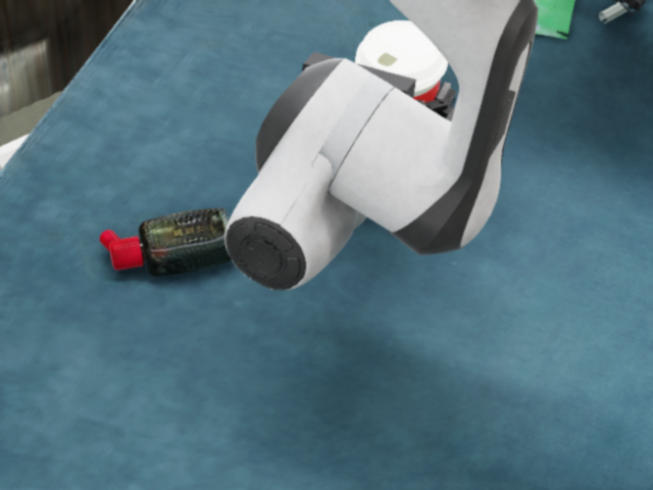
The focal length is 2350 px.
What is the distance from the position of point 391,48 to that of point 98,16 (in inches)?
36.24

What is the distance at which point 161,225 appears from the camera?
2017mm

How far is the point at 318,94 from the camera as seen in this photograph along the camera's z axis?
5.822ft

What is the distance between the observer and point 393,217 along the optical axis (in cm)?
178.4

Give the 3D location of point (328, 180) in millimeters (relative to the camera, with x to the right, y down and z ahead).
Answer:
(1, -49, 1785)

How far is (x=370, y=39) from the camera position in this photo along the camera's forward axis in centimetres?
203.4

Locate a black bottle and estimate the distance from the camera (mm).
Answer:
(205, 230), 2012 mm

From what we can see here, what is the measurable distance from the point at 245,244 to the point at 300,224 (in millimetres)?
49

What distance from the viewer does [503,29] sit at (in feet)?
5.385

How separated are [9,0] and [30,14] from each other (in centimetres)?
4.1

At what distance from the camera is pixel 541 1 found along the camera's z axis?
223.9cm

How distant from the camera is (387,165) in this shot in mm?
1767

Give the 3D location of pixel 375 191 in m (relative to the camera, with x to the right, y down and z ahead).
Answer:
(0.037, -0.040, 1.776)

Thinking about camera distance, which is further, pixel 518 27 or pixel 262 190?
pixel 262 190

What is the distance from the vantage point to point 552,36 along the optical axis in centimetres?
221.2

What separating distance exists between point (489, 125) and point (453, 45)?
0.079 metres

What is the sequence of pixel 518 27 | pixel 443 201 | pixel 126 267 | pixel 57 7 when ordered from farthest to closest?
pixel 57 7 → pixel 126 267 → pixel 443 201 → pixel 518 27

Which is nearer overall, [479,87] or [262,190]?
[479,87]
